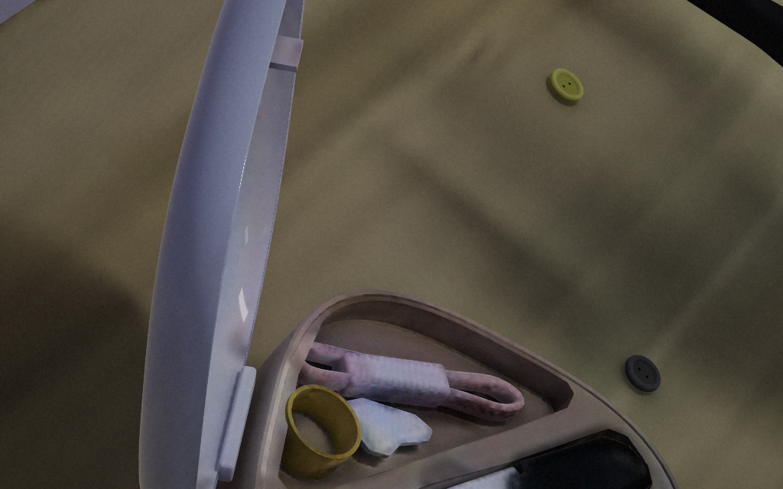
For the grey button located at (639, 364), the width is 0.012 m.
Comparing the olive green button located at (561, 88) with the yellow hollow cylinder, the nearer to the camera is the yellow hollow cylinder.
